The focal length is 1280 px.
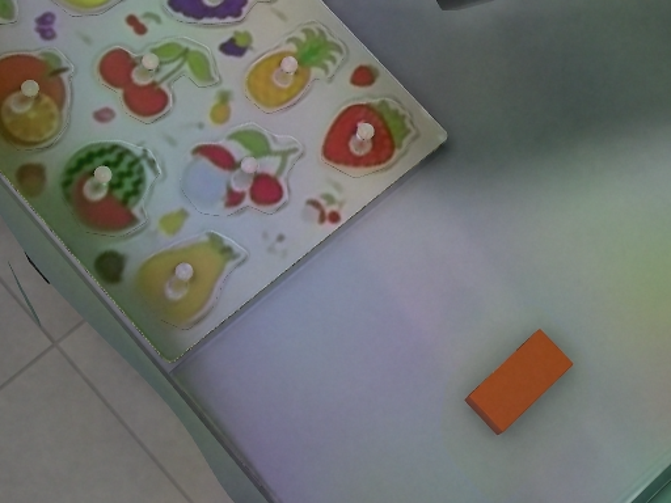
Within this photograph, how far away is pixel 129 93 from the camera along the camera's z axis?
2.516 ft

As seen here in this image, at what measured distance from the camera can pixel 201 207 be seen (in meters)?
0.752

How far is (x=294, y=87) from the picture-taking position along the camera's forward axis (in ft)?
2.557

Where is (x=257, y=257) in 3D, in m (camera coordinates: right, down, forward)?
(-0.045, 0.003, 0.748)

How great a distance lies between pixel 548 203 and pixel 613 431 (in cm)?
14.2

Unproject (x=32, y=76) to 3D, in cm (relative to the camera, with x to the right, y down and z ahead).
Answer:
(-18.0, -10.4, 76.3)

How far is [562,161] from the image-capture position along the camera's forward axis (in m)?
0.792

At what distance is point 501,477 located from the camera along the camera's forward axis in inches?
28.87

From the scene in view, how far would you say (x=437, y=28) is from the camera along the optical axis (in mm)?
809

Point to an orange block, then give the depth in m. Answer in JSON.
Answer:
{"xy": [518, 371], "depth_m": 0.736}

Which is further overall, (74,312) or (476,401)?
(74,312)

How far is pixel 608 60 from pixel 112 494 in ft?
2.761

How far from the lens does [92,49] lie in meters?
0.773

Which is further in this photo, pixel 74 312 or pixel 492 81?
pixel 74 312

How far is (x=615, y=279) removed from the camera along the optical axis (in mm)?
774

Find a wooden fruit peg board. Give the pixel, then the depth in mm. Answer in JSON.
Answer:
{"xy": [311, 223], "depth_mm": 757}

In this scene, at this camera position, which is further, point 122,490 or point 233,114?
point 122,490

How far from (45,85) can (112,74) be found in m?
0.040

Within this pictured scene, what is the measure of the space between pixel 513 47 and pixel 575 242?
0.132 metres
